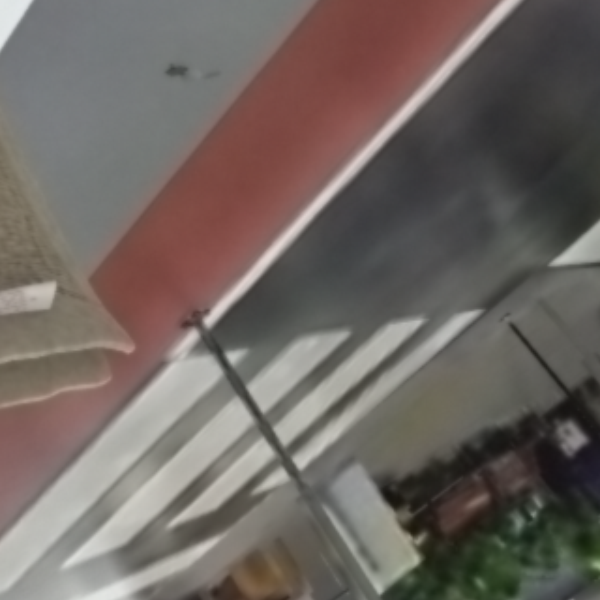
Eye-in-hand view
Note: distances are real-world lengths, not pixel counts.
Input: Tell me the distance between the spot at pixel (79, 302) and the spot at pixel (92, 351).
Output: 2.3 cm
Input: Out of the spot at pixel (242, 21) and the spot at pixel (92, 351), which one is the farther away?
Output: the spot at pixel (242, 21)
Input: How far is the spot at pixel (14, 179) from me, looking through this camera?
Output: 26.9 cm
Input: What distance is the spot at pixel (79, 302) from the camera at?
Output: 25.0 cm
